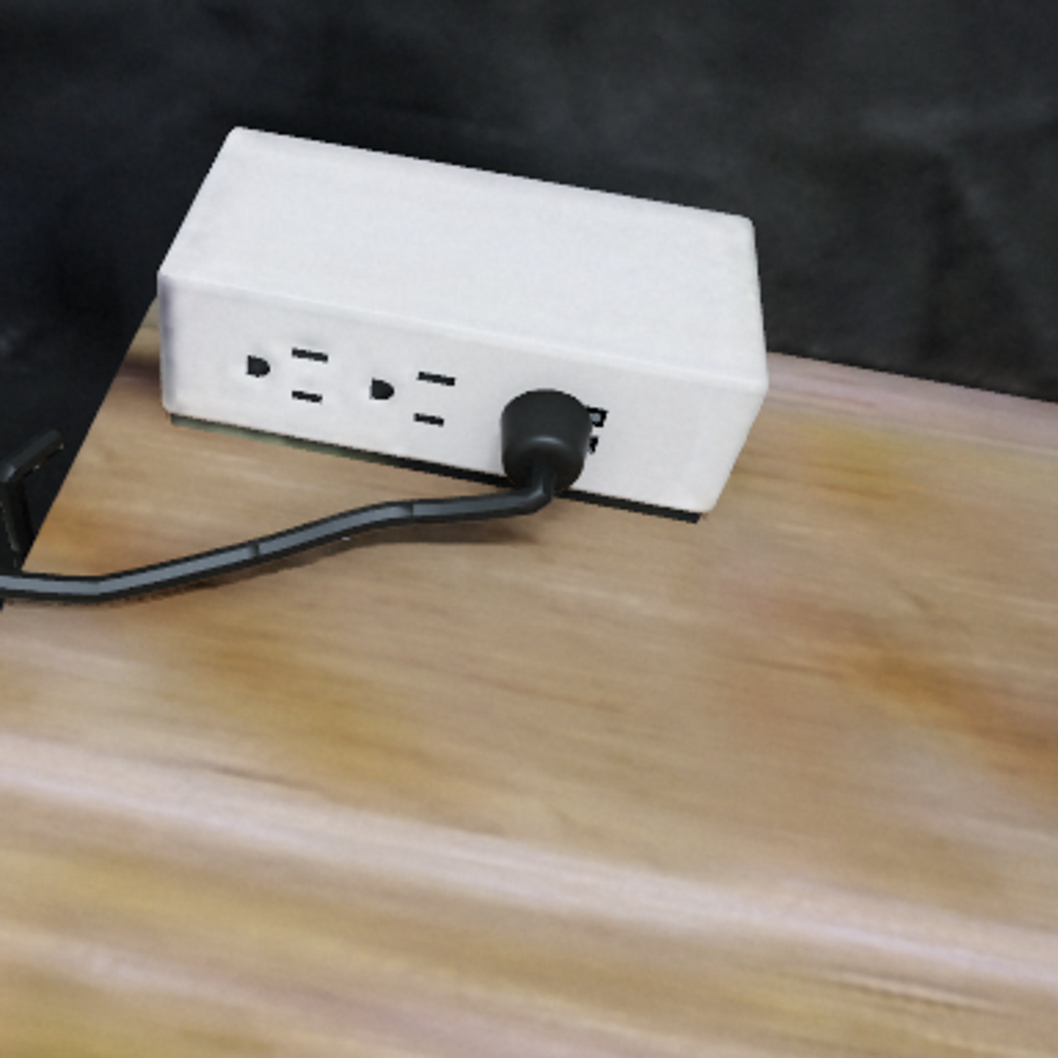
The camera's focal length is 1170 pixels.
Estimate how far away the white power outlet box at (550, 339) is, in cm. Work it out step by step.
True size ≈ 13.7 cm
Edge pixels: (160, 271), (768, 378)
Size in pixels = √((768 - 160)² + (378 - 271)²) = 617 px
Depth = focal length × true size / size in pixels = 1170 × 13.7 / 617 = 26.0 cm
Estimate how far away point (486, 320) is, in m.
0.261
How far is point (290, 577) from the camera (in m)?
0.269
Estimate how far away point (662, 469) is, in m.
0.278
